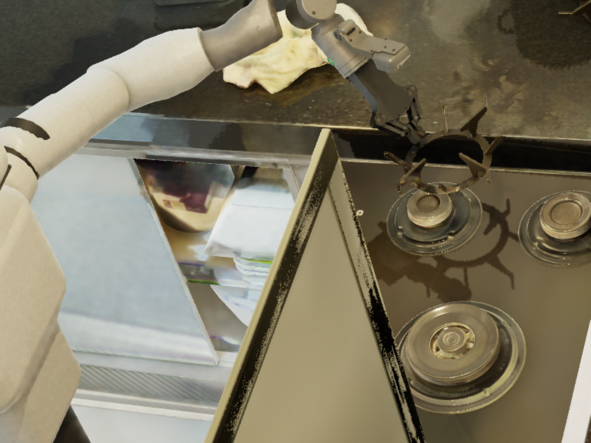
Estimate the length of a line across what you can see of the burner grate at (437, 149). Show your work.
Actual span ≈ 17.5 cm
Opposite edges: (390, 160), (502, 134)
Apparent span = √((502 - 390)² + (160 - 134)²) = 115 px
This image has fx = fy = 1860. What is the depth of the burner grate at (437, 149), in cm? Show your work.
Distance = focal length · actual span / apparent span = 1860 · 17.5 / 115 = 283.0 cm
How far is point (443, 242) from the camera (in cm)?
282.1
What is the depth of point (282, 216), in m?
3.37
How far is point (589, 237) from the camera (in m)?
2.76
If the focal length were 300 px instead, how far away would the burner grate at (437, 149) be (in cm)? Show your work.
Distance = focal length · actual span / apparent span = 300 · 17.5 / 115 = 45.7 cm
